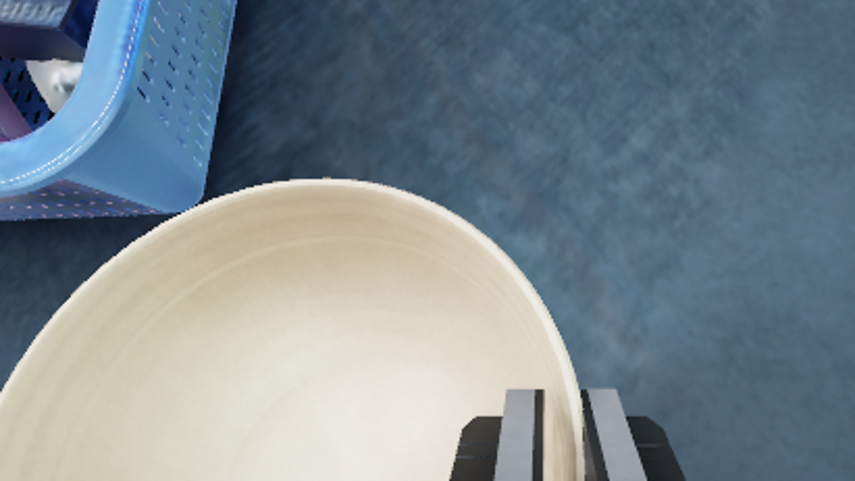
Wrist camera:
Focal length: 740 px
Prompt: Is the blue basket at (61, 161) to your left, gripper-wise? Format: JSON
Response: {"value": true}

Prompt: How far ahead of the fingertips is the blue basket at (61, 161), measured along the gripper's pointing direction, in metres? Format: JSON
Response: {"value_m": 0.106}

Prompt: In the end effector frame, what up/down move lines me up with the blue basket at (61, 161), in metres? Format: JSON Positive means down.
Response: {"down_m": -0.040}

